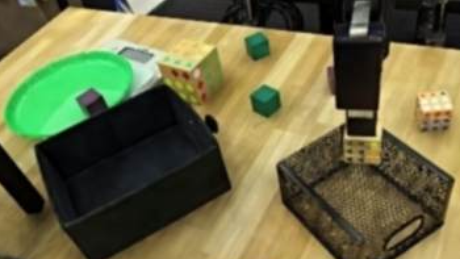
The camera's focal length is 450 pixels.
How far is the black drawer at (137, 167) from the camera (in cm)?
46.5
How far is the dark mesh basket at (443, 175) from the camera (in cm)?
39.4
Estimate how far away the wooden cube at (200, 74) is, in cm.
57.0
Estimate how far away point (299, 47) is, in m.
0.629
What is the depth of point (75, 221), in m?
0.403
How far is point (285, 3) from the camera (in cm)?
67.6
